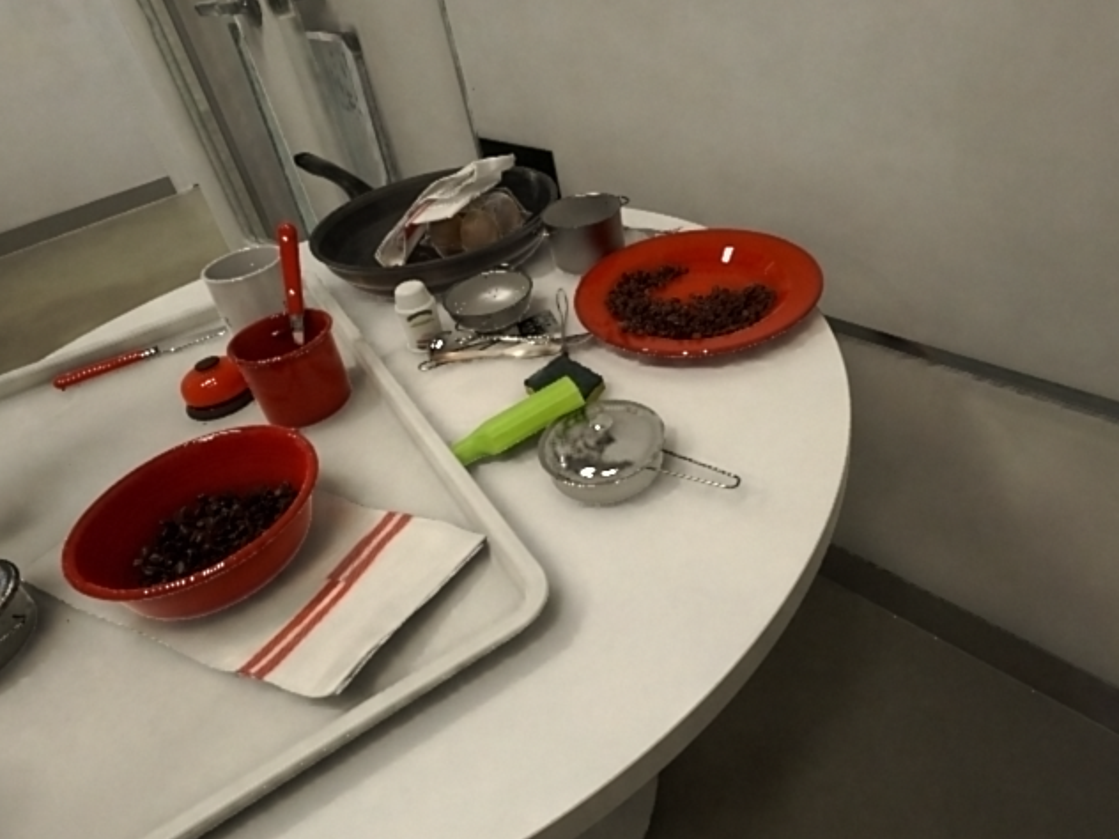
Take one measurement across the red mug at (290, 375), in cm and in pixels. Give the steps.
Physical size: about 11.2 cm
Opposite edges: (272, 315), (306, 426)
Size in pixels = sqrt((306 - 272)^2 + (426 - 315)^2) = 116 px
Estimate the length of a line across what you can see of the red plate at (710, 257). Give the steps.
Physical size: about 25.4 cm
Opposite edges: (573, 304), (823, 281)
Size in pixels = sqrt((823 - 573)^2 + (304 - 281)^2) = 251 px
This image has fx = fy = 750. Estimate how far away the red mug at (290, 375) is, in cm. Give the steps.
Distance from the camera = focal length * physical size / size in pixels = 750 * 11.2 / 116 = 72.4 cm
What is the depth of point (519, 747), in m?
0.414
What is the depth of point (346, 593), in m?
0.505
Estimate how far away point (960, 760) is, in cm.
106.2
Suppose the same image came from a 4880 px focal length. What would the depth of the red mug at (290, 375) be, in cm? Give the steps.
Distance from the camera = focal length * physical size / size in pixels = 4880 * 11.2 / 116 = 471.2 cm
